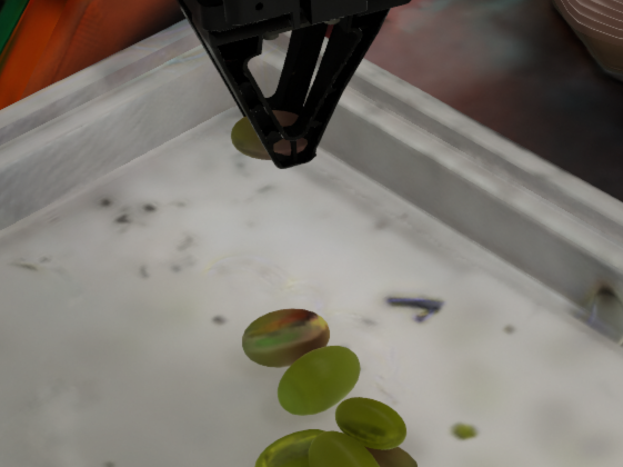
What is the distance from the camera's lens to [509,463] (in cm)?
60.6

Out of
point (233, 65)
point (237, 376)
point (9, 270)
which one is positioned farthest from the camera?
point (9, 270)

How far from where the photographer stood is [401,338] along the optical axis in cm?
65.7

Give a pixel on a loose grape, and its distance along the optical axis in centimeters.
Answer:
(368,427), 58.8 centimeters

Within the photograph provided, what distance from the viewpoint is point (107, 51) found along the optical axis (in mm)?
757

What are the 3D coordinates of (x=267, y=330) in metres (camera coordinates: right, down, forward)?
(-0.015, 0.034, 0.638)

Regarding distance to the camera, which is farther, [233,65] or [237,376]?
[237,376]

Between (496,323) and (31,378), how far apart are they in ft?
0.548

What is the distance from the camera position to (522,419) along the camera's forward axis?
24.48 inches

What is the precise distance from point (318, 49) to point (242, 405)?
125 mm

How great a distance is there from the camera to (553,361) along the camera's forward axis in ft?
2.111

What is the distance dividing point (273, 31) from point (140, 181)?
7.06 inches

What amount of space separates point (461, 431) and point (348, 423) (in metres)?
0.047

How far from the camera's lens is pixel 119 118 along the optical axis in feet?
2.401

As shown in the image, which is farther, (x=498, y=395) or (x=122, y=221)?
(x=122, y=221)

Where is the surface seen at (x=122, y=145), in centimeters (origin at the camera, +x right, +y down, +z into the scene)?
(-7.6, -3.5, 73.8)

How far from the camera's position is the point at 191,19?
60.2 centimetres

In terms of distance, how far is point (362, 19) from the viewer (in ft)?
1.964
